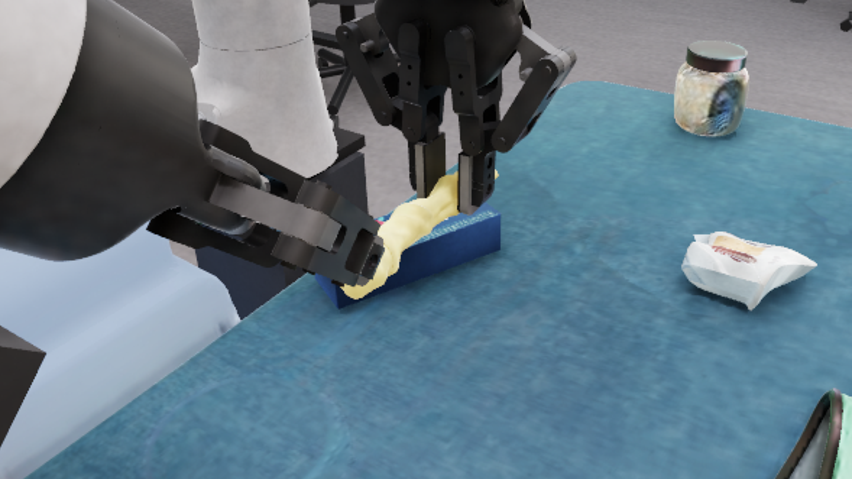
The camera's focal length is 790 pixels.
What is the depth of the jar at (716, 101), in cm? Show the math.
Physical span ≈ 8.1 cm
Opposite edges: (674, 97), (746, 104)
Apparent span = sqrt((746 - 674)^2 + (104 - 97)^2) = 72 px
Distance = focal length * physical span / apparent span = 790 * 8.1 / 72 = 88.9 cm
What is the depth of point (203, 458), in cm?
50.2
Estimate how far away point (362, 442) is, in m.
0.513
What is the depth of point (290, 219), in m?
0.230
